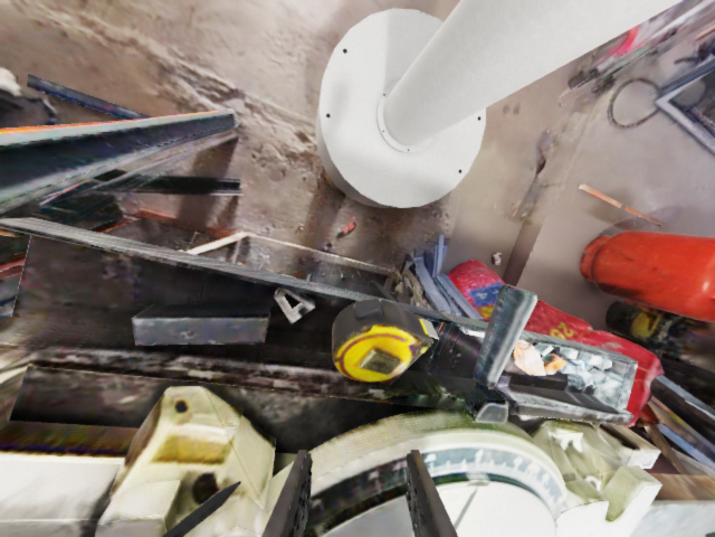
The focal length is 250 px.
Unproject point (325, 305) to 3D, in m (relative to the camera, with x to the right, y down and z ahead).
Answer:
(-0.030, 0.035, 0.235)

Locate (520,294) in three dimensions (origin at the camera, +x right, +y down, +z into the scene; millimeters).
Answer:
(115, 19, 177)

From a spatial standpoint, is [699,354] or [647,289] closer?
[647,289]

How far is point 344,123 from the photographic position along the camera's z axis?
0.688 metres

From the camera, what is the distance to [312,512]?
0.168 meters

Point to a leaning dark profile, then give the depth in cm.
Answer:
(67, 156), 33.0 cm

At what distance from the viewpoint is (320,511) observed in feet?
0.552

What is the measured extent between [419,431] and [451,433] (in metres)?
0.025

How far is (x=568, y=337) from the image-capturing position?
71.1 cm

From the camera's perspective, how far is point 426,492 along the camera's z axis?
9.5cm

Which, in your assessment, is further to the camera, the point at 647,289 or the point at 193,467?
the point at 647,289

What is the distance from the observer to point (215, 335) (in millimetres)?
193

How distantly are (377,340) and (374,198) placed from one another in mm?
625

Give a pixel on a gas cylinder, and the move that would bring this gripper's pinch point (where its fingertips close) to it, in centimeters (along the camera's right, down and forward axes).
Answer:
(683, 281), offset (112.3, -5.5, 74.1)

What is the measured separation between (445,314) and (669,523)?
1.146 feet

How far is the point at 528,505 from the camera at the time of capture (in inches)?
8.03

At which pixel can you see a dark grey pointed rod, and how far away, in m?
(189, 526), 0.137 m

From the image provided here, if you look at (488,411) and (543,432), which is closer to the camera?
(488,411)

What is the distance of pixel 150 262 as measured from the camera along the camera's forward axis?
0.644 ft

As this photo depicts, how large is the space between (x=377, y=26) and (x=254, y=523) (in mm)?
941
